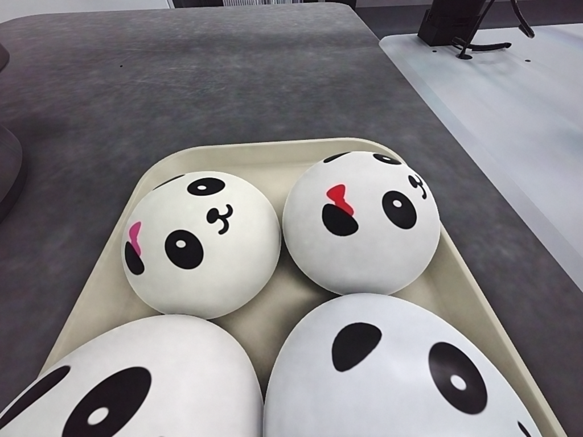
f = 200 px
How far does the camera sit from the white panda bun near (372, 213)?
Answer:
6.7 centimeters
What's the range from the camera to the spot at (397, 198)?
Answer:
6.8 centimeters
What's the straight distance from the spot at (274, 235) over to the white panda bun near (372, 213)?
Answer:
4.1 centimeters
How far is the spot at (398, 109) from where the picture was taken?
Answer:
19.9 centimeters
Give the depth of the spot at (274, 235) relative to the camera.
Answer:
8.8 centimeters
